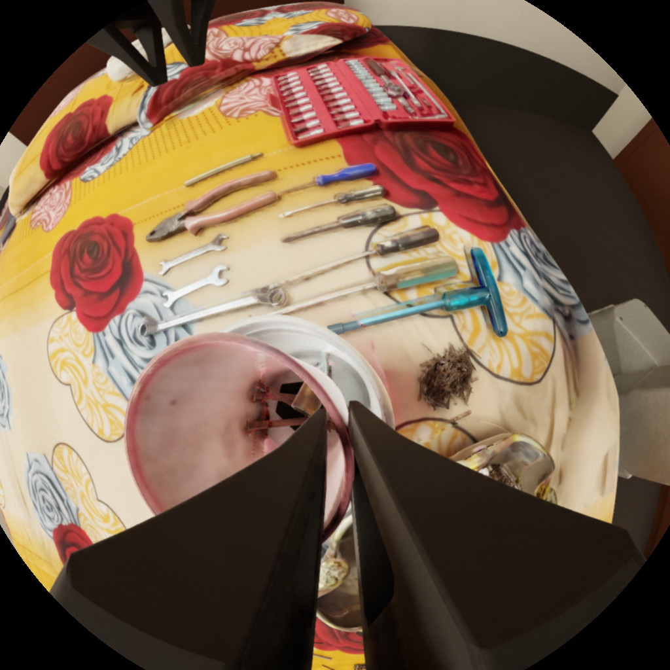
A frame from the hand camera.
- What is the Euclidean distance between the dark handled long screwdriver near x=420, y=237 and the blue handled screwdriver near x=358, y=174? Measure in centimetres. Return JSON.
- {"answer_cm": 11.3}
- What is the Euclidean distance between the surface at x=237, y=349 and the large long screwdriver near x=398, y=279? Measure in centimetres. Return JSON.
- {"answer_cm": 21.1}
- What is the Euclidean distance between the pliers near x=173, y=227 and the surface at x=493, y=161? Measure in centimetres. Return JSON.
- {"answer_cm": 124.8}
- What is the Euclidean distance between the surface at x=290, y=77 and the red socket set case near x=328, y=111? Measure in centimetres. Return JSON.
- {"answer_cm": 14.4}
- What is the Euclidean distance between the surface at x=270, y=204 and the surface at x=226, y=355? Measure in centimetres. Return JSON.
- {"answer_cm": 27.4}
